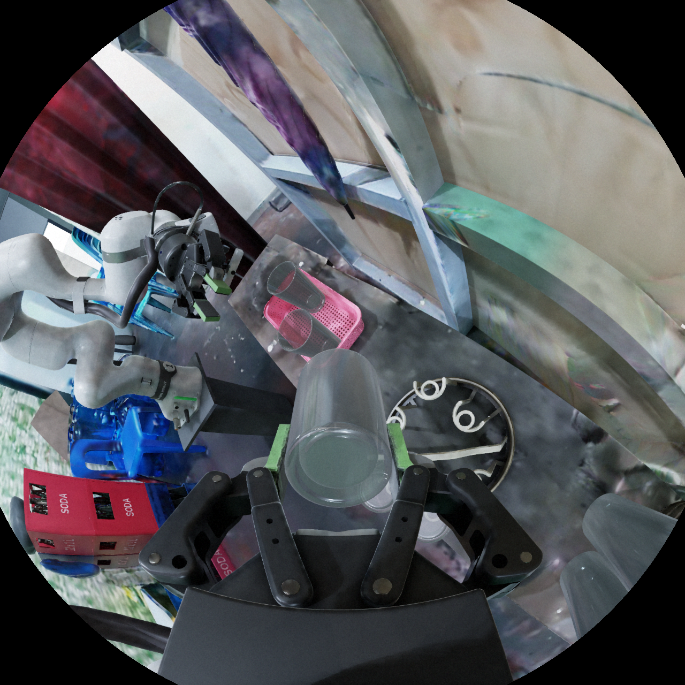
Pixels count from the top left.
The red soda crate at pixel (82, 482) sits 68.1 cm from the camera.
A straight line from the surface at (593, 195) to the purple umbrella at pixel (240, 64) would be 37.6 cm long.
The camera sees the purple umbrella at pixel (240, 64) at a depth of 15.0 cm.
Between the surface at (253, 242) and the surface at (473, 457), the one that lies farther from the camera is the surface at (253, 242).
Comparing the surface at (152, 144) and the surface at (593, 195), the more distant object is the surface at (152, 144).
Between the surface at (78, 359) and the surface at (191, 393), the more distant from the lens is the surface at (191, 393).
